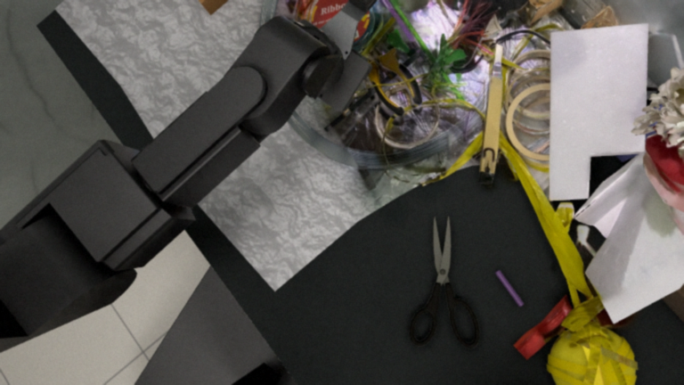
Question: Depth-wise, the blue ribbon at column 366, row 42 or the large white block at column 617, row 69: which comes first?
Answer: The large white block

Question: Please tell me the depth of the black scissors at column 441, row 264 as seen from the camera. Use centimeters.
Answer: 64.6 centimetres

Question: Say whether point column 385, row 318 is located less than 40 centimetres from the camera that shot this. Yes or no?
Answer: No

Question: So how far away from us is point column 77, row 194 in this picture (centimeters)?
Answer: 47.6 centimetres

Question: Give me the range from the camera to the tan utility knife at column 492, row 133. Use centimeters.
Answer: 65.1 centimetres

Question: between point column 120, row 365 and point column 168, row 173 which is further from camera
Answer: Point column 120, row 365

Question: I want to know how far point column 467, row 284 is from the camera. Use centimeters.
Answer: 64.5 centimetres

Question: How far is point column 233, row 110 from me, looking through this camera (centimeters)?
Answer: 47.1 centimetres

